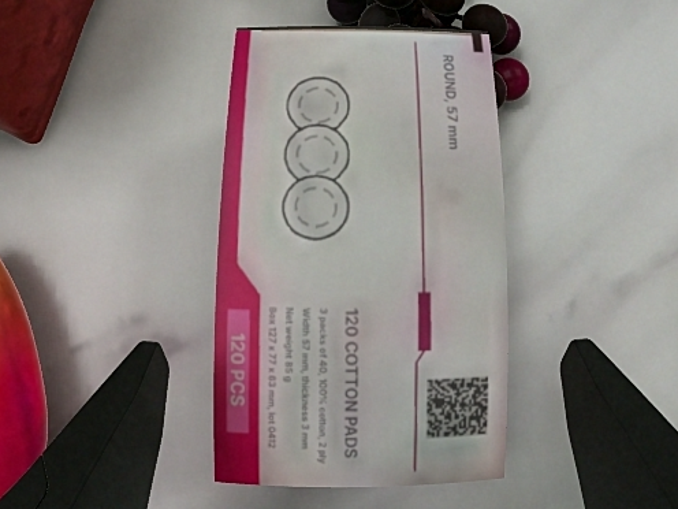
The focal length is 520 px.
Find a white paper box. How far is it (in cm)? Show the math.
Pixel: (369, 121)
Endpoints: (217, 256), (506, 256)
Size in the image = 506 - 217 = 289 px
Actual size ~ 7.6 cm
Distance = focal length * actual size / size in the image = 520 * 7.6 / 289 = 13.7 cm
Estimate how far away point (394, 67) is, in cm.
14.4
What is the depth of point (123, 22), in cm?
21.9
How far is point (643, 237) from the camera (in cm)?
19.7
